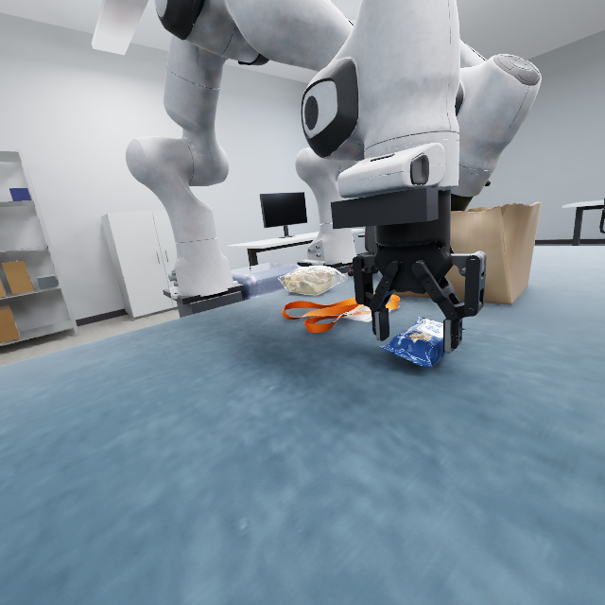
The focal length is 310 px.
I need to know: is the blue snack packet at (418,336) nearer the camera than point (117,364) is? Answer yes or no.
Yes
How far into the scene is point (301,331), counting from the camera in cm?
50.2
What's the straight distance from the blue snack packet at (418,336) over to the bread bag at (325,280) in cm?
35.1
